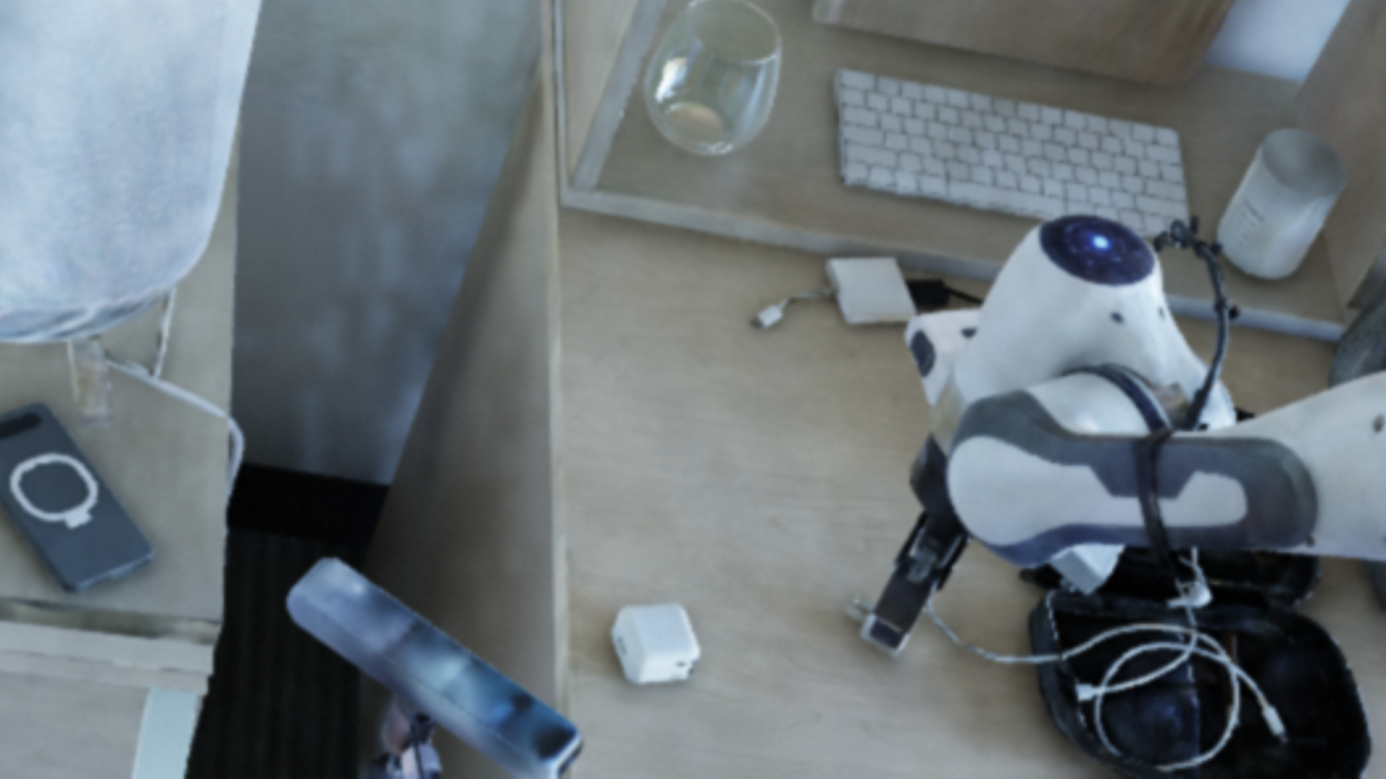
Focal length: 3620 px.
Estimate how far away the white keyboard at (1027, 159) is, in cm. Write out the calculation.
Actual span ~ 27.6 cm
Endpoints: (836, 125), (1185, 188)
Span in pixels = sqrt((1185 - 836)**2 + (188 - 125)**2) = 355 px
Depth = focal length * actual span / span in pixels = 3620 * 27.6 / 355 = 281.4 cm
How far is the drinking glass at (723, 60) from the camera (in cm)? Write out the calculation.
Actual span ~ 11.3 cm
Endpoints: (681, 146), (751, 5)
Span in pixels = sqrt((751 - 681)**2 + (146 - 5)**2) = 157 px
Depth = focal length * actual span / span in pixels = 3620 * 11.3 / 157 = 260.5 cm
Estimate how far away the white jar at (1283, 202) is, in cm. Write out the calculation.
Actual span ~ 11.4 cm
Endpoints: (1246, 273), (1318, 137)
Span in pixels = sqrt((1318 - 1246)**2 + (273 - 137)**2) = 154 px
Depth = focal length * actual span / span in pixels = 3620 * 11.4 / 154 = 268.0 cm
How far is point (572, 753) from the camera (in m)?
1.903
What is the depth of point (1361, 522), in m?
1.908
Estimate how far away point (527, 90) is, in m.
2.890
